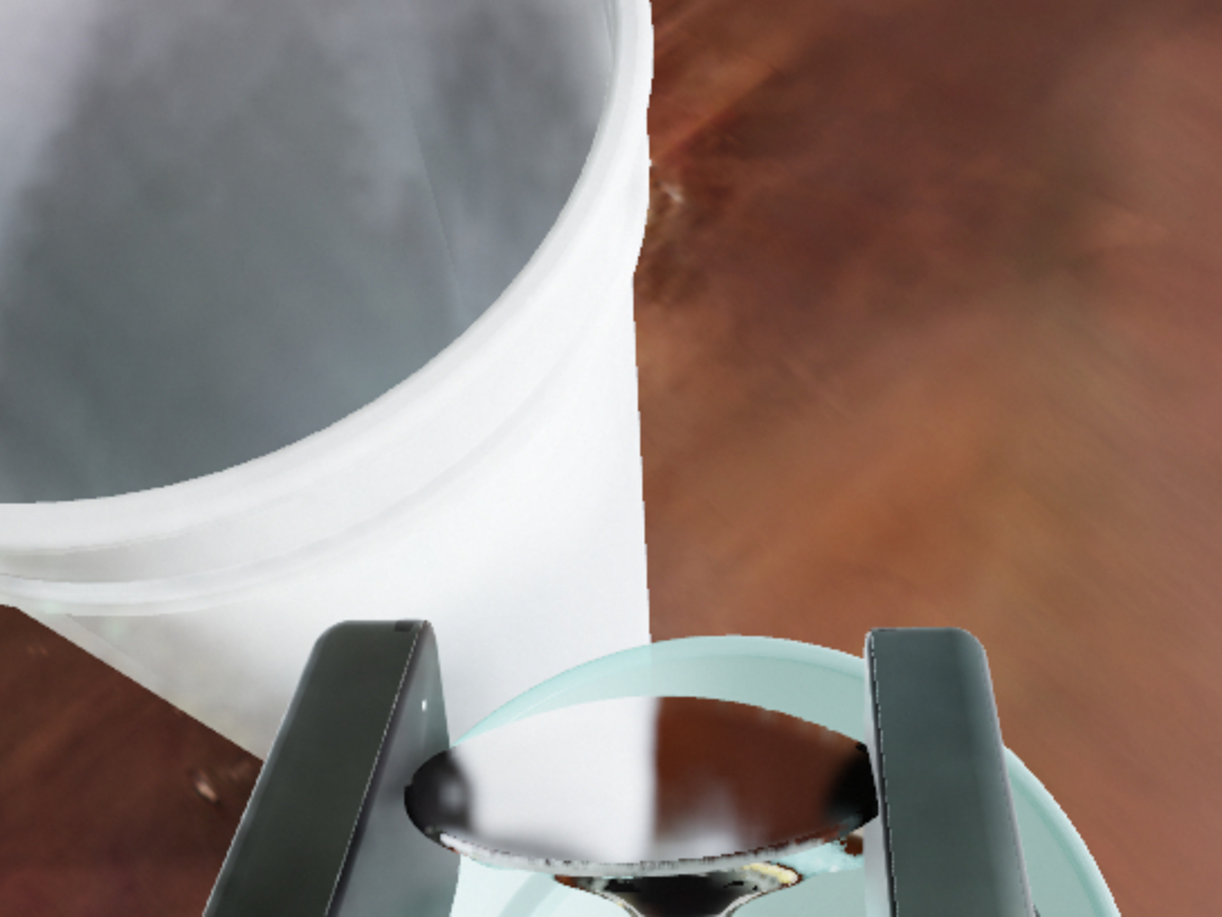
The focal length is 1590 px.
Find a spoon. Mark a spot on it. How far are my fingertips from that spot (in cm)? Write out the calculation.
Where the fingertips would meet: at (666, 738), depth: about 10.0 cm
Spoon: at (598, 790), depth: about 7.8 cm
Forward = object depth - fingertip depth = 7.8 - 10.0 = -2.2 cm
Right of the fingertips: about -0.2 cm
Down from the fingertips: about -0.3 cm
Straight-line distance = sqrt(forward^2 + right^2 + down^2) = sqrt((-2.2)^2 + (-0.2)^2 + (-0.3)^2) = 2.2 cm
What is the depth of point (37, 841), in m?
0.302
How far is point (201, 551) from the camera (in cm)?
13.0
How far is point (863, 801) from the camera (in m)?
0.082
